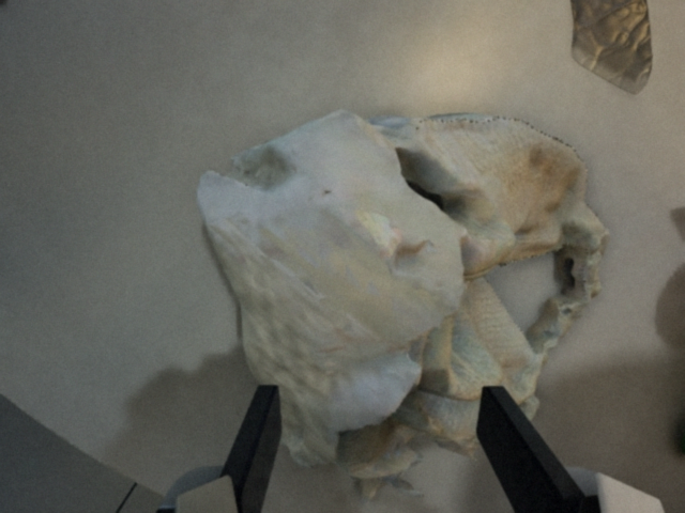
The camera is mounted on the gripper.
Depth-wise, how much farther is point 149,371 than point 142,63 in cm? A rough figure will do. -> approx. 5 centimeters
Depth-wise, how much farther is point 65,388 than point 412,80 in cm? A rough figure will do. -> approx. 5 centimeters
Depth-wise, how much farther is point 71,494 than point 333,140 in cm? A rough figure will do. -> approx. 38 centimeters
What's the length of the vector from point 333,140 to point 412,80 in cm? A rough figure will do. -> approx. 9 centimeters
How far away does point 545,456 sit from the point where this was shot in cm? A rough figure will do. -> approx. 8 centimeters
